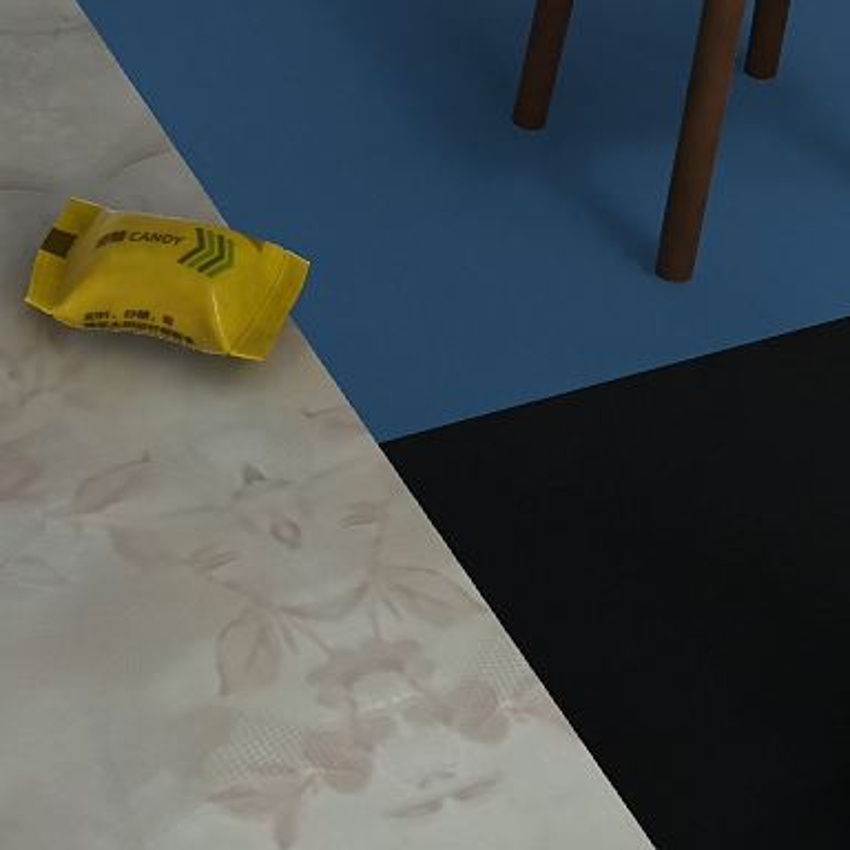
Give me the range from the camera to the yellow wrapped candy near 83,286. I need it in centimeters.

33.1 cm

From this photo, how wide is the yellow wrapped candy near 83,286? I need it in centimeters.

2.1 cm

